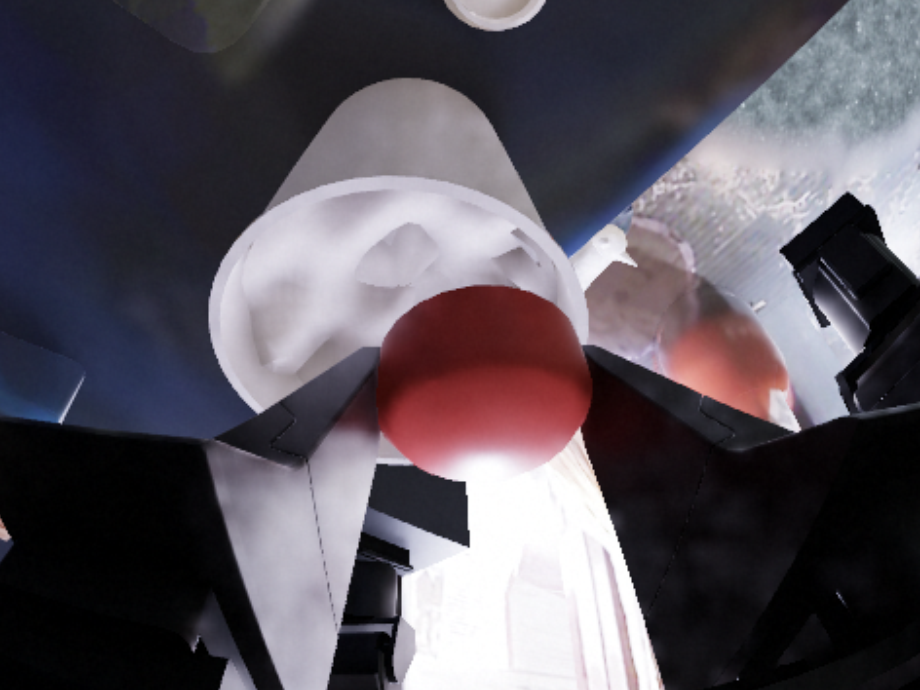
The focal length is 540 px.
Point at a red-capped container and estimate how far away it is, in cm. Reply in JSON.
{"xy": [437, 402], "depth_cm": 9.0}
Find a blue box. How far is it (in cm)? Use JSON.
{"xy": [41, 383], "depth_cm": 32.4}
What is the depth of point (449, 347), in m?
0.087
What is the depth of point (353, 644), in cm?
36.1
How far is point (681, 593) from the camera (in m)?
0.063
